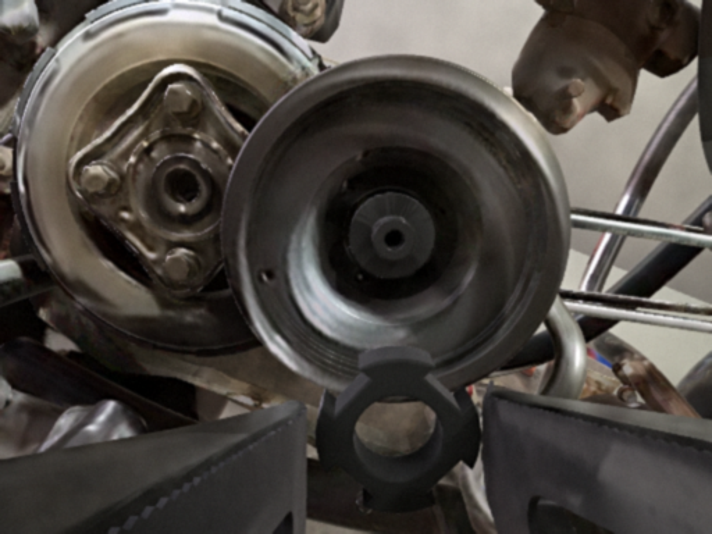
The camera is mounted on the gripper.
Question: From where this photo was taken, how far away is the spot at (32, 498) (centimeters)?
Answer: 1.7 cm or so.

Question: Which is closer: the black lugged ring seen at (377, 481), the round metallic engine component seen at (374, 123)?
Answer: Looks like the black lugged ring.

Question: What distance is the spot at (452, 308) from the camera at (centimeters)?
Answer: The camera is 14.0 cm from the spot at (452, 308).

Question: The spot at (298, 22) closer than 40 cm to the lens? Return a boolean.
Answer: True

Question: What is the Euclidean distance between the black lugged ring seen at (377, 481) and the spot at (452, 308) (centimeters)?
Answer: Best guess: 8.1 cm.

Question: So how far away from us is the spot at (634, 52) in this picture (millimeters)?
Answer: It's about 215 mm away.

